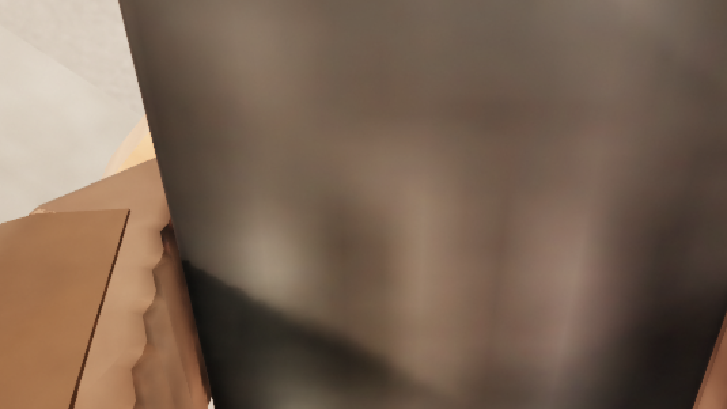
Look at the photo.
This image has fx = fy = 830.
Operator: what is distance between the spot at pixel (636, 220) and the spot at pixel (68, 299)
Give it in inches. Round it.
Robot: 2 inches
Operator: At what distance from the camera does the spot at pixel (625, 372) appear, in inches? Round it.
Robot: 3 inches
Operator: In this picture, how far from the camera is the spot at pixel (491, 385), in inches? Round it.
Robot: 3 inches
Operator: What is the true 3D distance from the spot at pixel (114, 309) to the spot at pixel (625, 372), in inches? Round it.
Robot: 2 inches
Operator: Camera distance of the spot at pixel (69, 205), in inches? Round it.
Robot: 3 inches
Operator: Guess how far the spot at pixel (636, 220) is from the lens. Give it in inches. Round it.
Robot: 3 inches
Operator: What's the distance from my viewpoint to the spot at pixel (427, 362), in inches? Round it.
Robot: 3 inches
